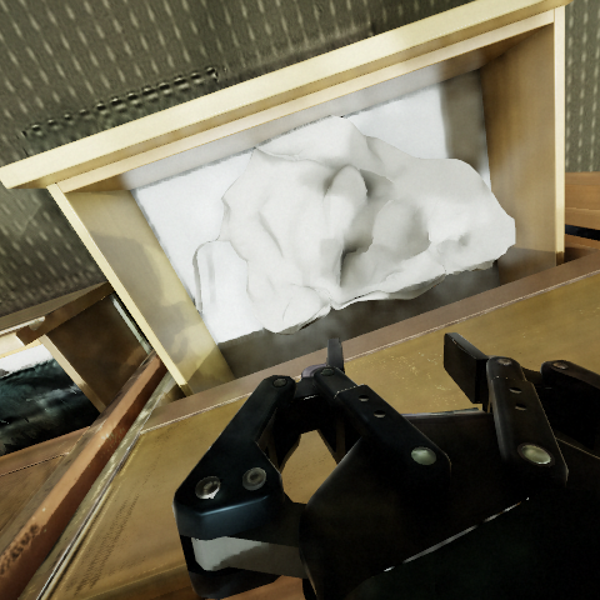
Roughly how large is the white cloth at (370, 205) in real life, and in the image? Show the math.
Physical size ~ 38.3 cm
Edge pixels: (240, 258), (471, 166)
Apparent size = sqrt((471 - 240)**2 + (258 - 166)**2) = 249 px
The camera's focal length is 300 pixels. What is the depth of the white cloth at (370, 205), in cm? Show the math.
Distance from the camera = focal length * physical size / apparent size = 300 * 38.3 / 249 = 46.1 cm
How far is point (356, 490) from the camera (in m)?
0.07
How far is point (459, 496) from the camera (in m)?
0.06
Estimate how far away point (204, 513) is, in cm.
6.3
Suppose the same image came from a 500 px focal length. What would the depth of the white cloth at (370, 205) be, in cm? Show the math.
Distance from the camera = focal length * physical size / apparent size = 500 * 38.3 / 249 = 76.9 cm
